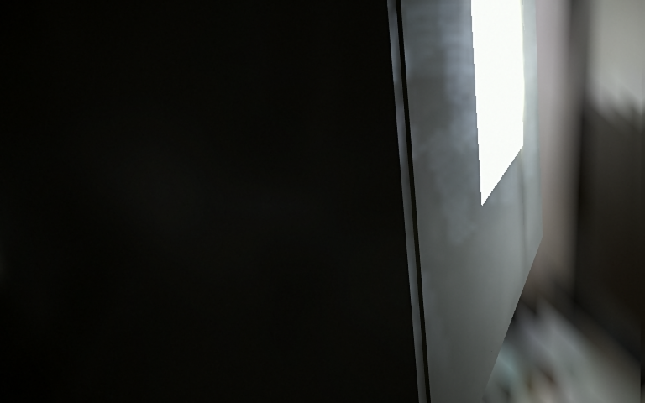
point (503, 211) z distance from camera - 15.2 feet.
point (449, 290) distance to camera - 10.9 feet.
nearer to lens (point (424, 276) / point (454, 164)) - Point (424, 276).
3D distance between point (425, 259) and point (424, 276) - 0.2 feet.
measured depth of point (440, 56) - 10.4 feet.
